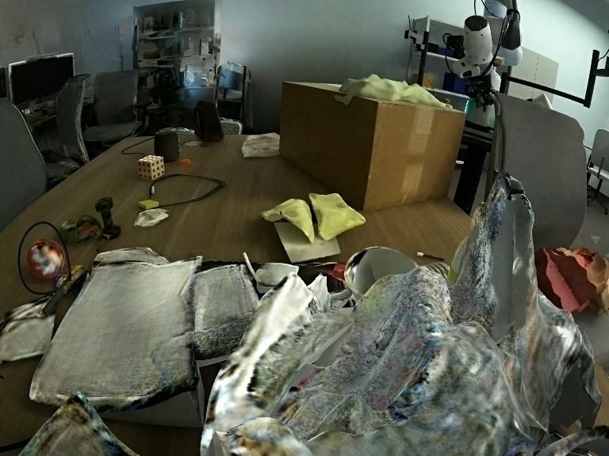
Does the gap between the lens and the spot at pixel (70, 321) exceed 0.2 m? yes
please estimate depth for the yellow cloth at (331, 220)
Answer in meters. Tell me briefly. 0.592 m or so.
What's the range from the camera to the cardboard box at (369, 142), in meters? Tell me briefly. 0.659 m from the camera.
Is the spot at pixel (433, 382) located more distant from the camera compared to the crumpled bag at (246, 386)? no
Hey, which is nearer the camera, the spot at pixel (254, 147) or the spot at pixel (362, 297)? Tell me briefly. It looks like the spot at pixel (362, 297) is nearer.
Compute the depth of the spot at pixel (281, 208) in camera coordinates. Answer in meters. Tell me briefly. The depth is 0.657 m.
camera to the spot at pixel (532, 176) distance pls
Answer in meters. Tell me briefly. 0.736 m.
